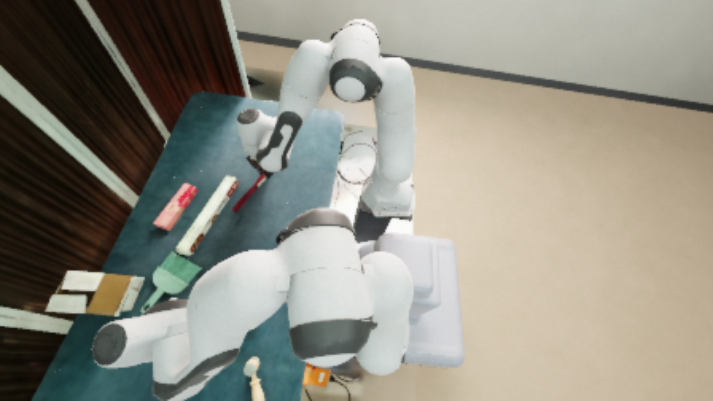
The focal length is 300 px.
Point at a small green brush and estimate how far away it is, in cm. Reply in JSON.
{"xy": [171, 268], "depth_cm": 102.1}
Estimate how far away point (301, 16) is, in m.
2.541
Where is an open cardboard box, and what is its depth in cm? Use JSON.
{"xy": [77, 299], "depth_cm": 80.9}
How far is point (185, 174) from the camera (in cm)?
121.1
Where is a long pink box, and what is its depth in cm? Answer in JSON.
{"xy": [167, 220], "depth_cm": 107.7}
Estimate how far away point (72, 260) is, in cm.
121.6
